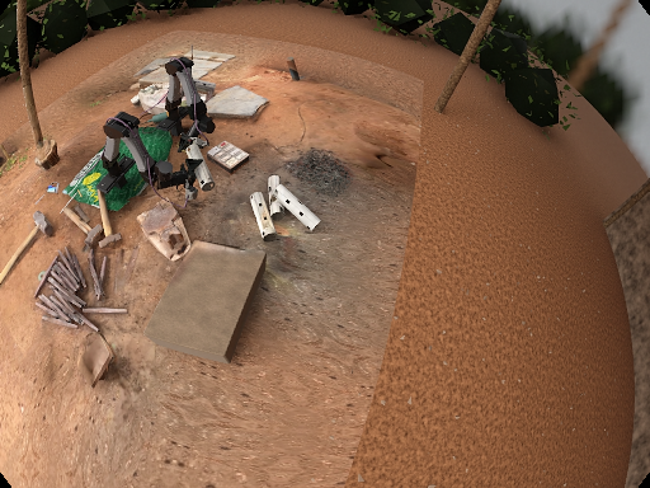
Query: Next, the distance between the irregular brown block at (158, 230) and the hammer at (90, 239). [mm] Use a full sentence.
Result: distance from the irregular brown block at (158, 230) to the hammer at (90, 239) is roughly 335 mm
Query: Given 400 mm, is the hammer at (90, 239) nearer the camera than that?
Result: No
Query: Is it more than 400 mm from the camera to the irregular brown block at (158, 230)?
Result: Yes
Query: Estimate, in the real 3D scene, the distance from the grey stone slab at (250, 104) to the switch box at (235, 159). [mm] Use a full sentence.
Result: The Euclidean distance from the grey stone slab at (250, 104) to the switch box at (235, 159) measures 531 mm.
Query: How far away does the switch box at (235, 159) sit from the point where this was shot (mm)? Use a full sentence.
Result: By my estimate, the switch box at (235, 159) is 1279 mm from the camera.
